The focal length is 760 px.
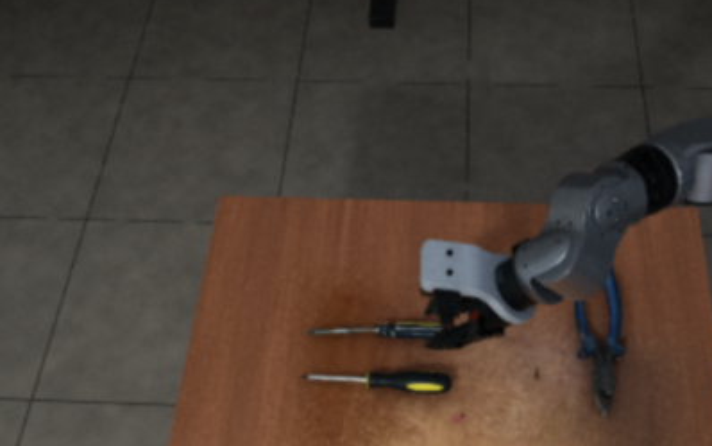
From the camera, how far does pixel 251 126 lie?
80.02 inches

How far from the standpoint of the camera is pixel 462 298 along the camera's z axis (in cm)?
66.7

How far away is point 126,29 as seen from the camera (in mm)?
2268

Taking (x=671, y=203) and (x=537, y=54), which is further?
(x=537, y=54)

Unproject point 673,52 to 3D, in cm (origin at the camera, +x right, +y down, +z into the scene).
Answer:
(86.6, -46.1, 205.2)

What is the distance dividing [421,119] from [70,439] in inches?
44.02

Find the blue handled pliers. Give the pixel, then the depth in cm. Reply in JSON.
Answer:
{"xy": [603, 389], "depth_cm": 78.7}

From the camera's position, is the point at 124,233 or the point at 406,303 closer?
the point at 406,303

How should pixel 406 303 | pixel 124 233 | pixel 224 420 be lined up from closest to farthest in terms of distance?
pixel 224 420 → pixel 406 303 → pixel 124 233

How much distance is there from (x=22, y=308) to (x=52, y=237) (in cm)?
19.3

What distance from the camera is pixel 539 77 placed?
6.700ft

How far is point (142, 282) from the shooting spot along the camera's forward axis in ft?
5.91

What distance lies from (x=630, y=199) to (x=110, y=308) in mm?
1404

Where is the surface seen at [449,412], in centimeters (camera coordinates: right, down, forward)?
(10.2, 20.5, 80.6)

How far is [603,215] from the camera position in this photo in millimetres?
617

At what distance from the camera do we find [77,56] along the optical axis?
2224 mm

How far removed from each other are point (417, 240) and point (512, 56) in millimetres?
1306

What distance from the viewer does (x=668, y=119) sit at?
1.93 m
